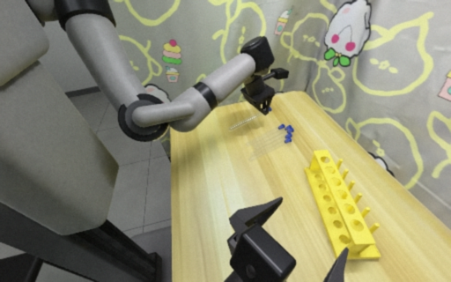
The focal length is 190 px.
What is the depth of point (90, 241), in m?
0.485
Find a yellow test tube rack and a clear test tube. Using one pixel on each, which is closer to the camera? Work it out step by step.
Yellow test tube rack: at (321, 179), depth: about 51.8 cm
Clear test tube: at (230, 129), depth: about 62.8 cm
Comparison: 51.8 < 62.8
Answer: yellow test tube rack
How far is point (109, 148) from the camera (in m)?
1.851
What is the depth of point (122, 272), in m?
0.632
